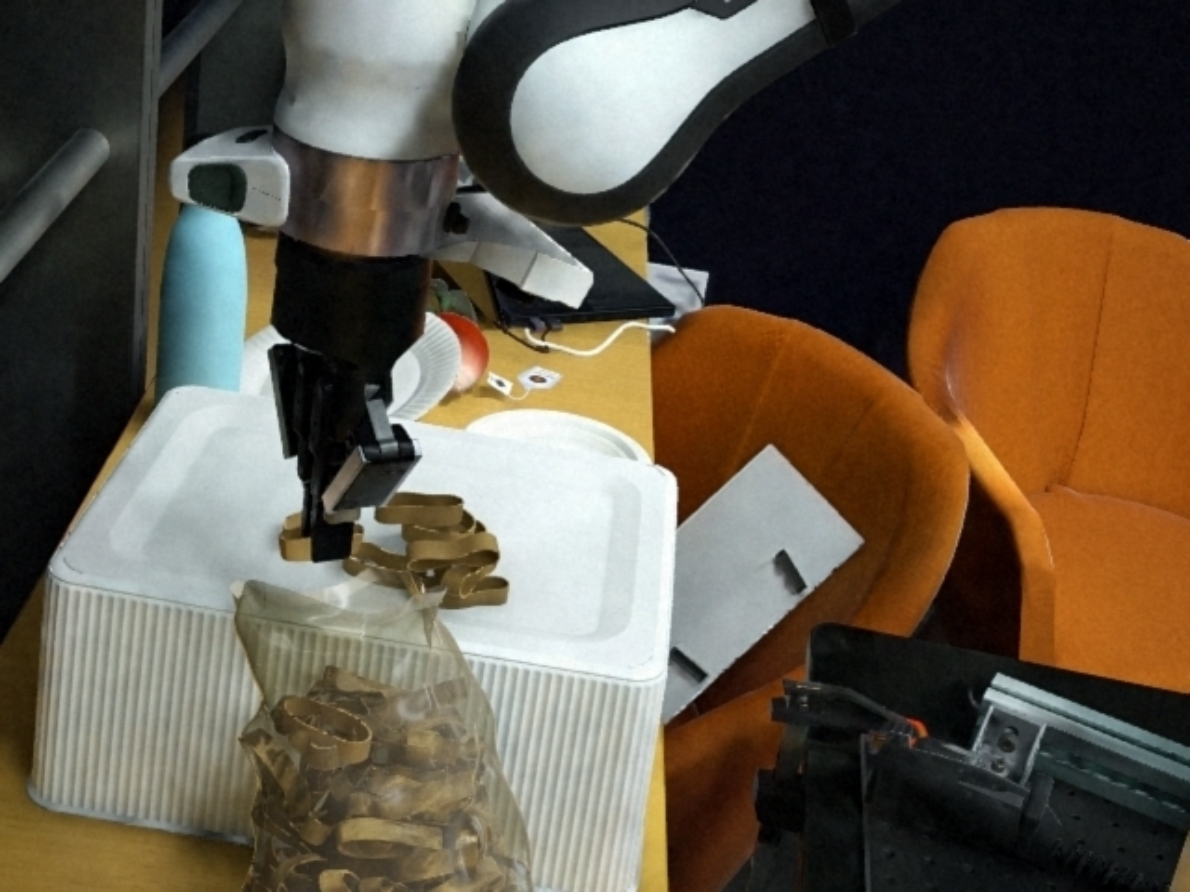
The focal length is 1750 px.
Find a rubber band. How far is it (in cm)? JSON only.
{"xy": [426, 550], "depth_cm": 101.6}
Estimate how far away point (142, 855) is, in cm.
103.0
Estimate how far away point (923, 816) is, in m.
1.098
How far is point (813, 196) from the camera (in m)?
2.754
